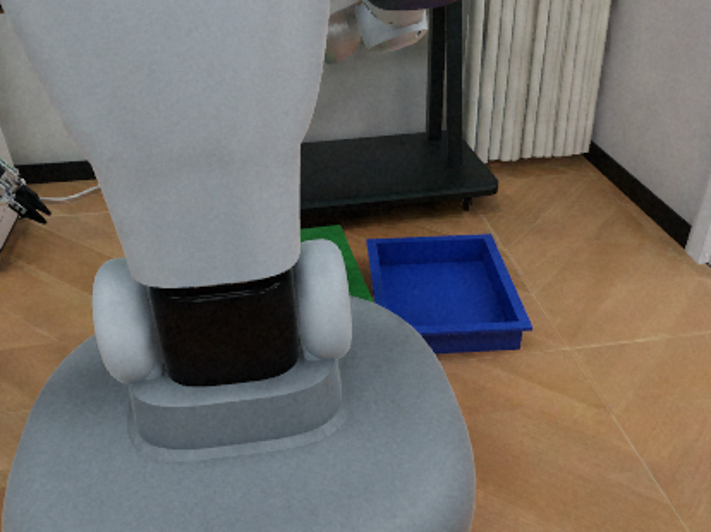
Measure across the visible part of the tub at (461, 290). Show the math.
Actual size: about 29.6 cm
Edges: (374, 297), (516, 291)
Size in the image = sqrt((516 - 374)^2 + (297 - 291)^2) = 142 px
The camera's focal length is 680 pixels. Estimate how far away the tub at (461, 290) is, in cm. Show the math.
Distance from the camera = focal length * actual size / size in the image = 680 * 29.6 / 142 = 141.7 cm
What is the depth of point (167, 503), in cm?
71.6
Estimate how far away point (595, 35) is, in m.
1.900
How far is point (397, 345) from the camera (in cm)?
93.6
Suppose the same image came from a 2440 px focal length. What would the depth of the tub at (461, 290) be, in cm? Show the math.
Distance from the camera = focal length * actual size / size in the image = 2440 * 29.6 / 142 = 508.6 cm
